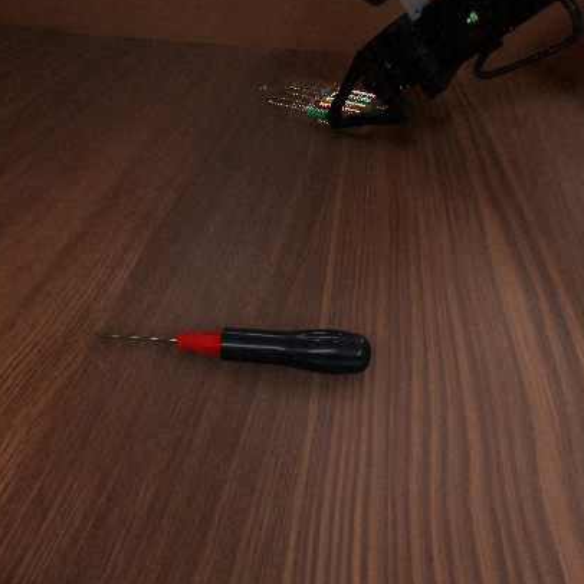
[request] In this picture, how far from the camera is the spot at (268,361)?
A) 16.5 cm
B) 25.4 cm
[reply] B
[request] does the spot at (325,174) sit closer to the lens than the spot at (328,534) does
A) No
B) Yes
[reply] A
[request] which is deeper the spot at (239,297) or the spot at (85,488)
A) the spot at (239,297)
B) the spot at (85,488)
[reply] A
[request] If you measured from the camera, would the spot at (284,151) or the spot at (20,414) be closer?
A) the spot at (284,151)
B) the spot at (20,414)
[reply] B
